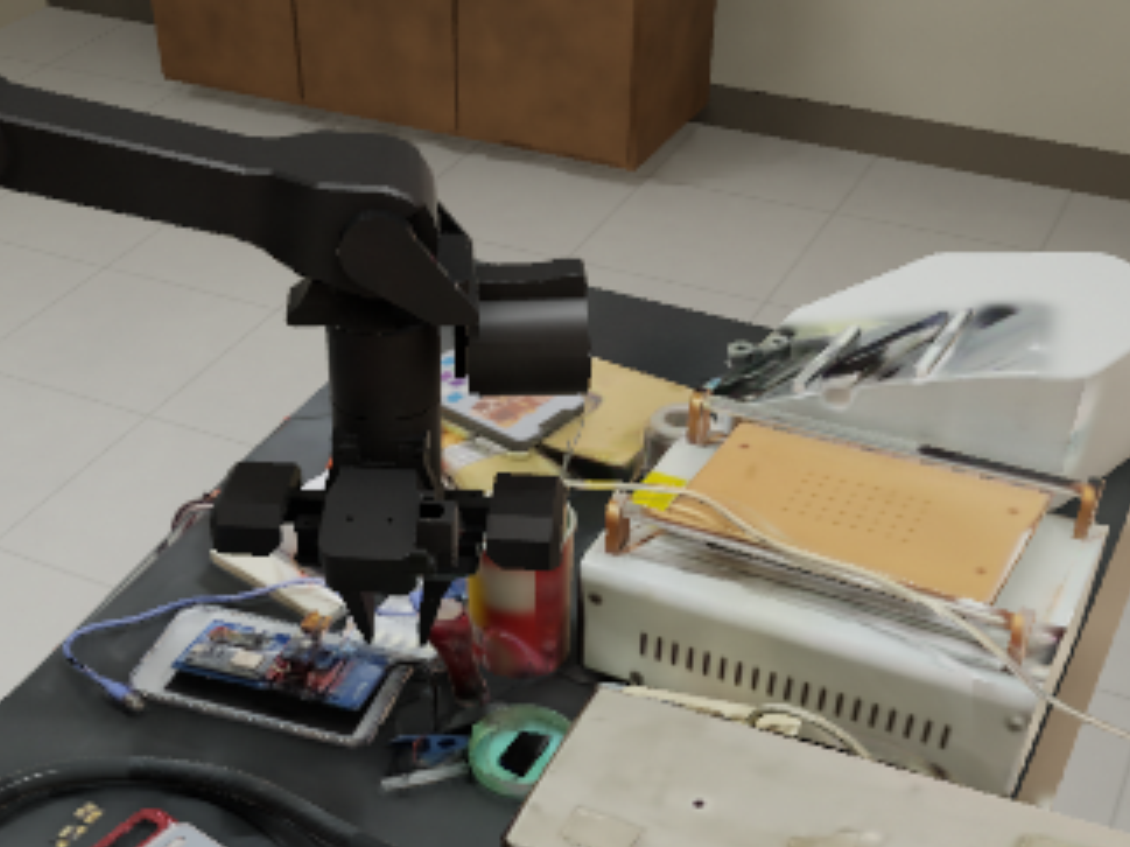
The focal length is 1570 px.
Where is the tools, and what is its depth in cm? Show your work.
Pixel: (813, 362)
Edges: (724, 375), (954, 341)
Size in the image = √((954 − 724)² + (375 − 341)²) = 232 px
Real size ≈ 16.4 cm
Distance from the camera = focal length × real size ÷ size in the image = 1570 × 16.4 ÷ 232 = 111.0 cm
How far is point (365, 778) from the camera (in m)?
0.961
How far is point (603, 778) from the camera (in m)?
0.709
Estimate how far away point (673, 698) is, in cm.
94.2
